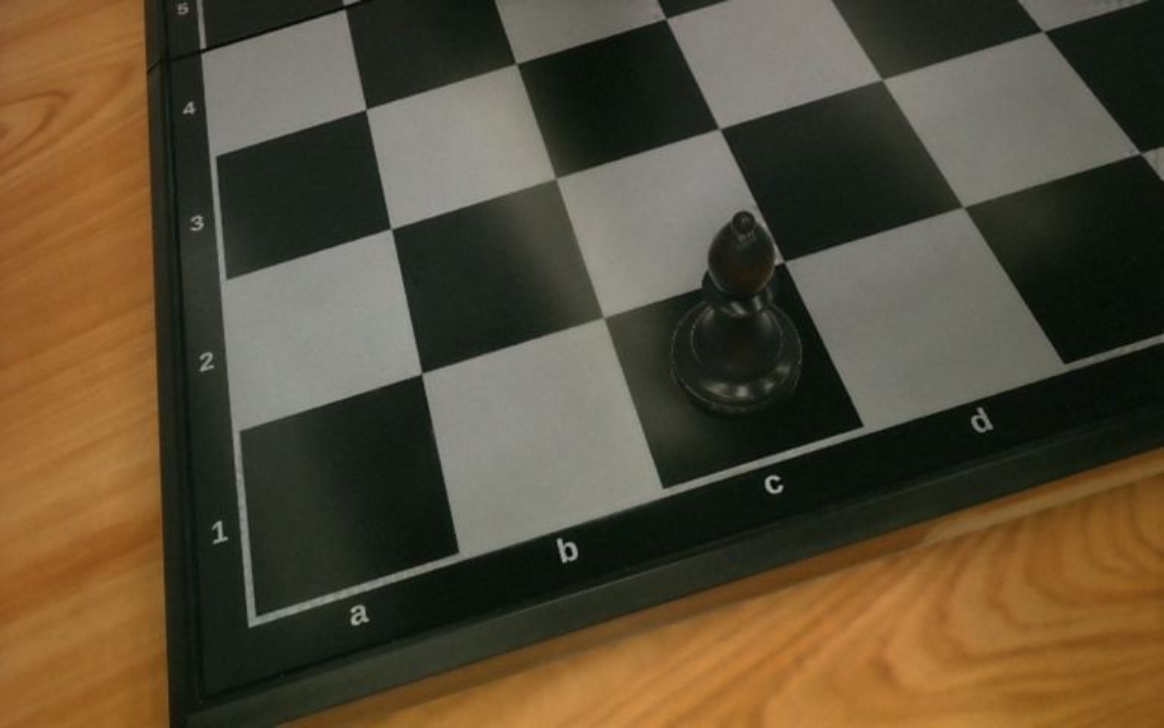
<question>Estimate the black bishop at (734, 357)'s real width, not how big it looks in the image.</question>
<answer>16 mm</answer>
<question>Could you estimate how far the black bishop at (734, 357) is from the camera?</question>
<answer>126 mm</answer>
